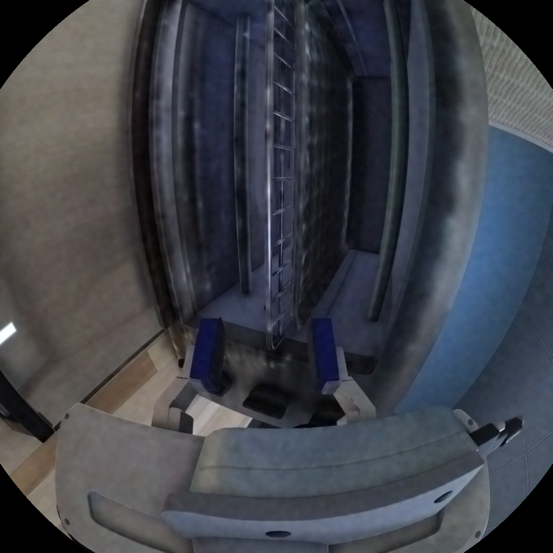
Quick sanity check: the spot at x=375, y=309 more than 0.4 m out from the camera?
No.
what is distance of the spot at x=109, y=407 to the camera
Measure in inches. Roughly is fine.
Approximately 6 in.
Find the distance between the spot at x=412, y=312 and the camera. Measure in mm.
Approximately 108 mm.
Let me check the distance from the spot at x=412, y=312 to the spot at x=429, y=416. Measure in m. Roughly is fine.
Approximately 0.07 m.
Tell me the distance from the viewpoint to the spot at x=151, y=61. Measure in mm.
Approximately 93 mm.
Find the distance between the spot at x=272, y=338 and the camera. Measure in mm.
Approximately 174 mm.
